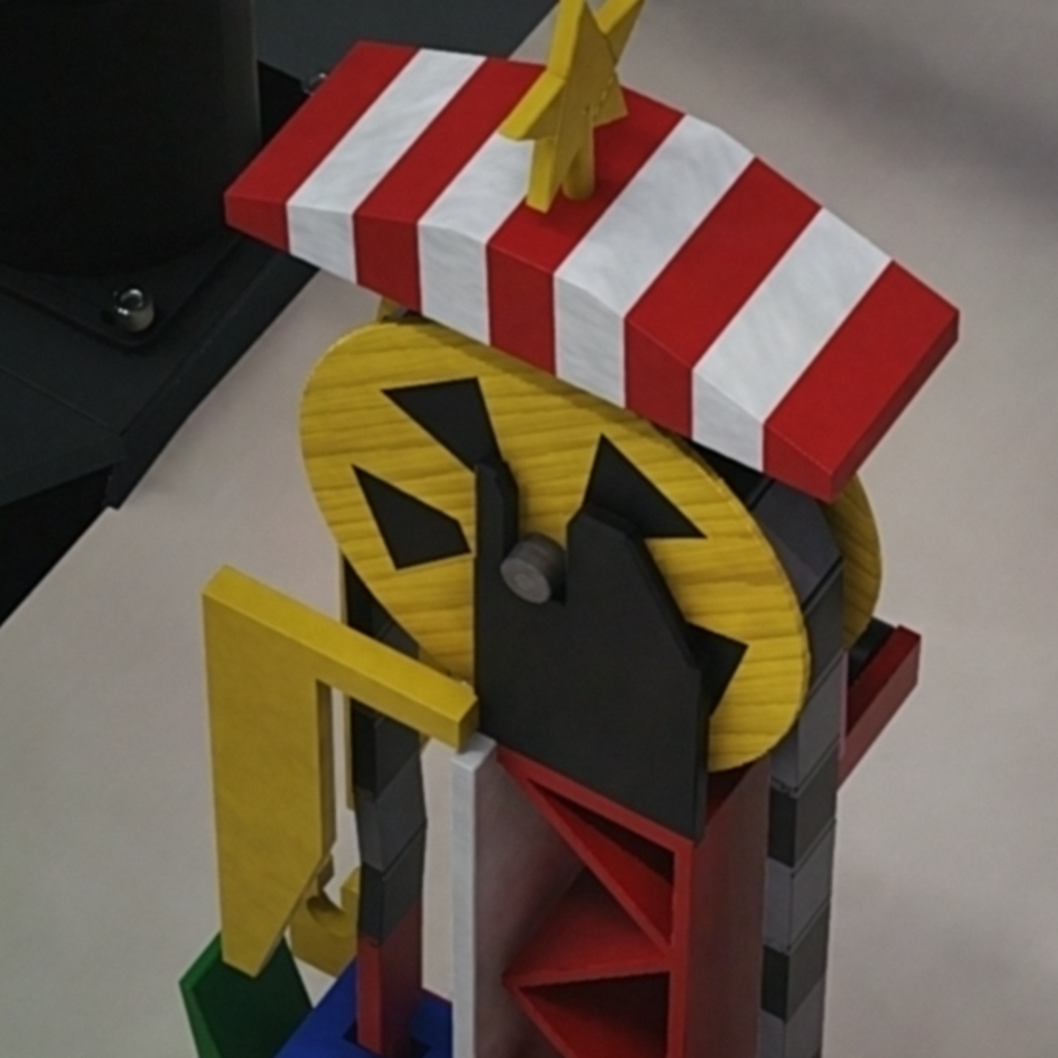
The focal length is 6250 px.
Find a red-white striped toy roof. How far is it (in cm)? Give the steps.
Location: (414, 143)
Edges: (338, 65), (950, 349)
Apparent span = √((950 − 338)² + (349 − 65)²) = 675 px
Actual span ≈ 9.3 cm
Distance from the camera = focal length × actual span ÷ apparent span = 6250 × 9.3 ÷ 675 = 86.1 cm
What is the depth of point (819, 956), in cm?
89.5
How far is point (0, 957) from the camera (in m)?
1.209
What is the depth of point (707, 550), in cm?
81.7
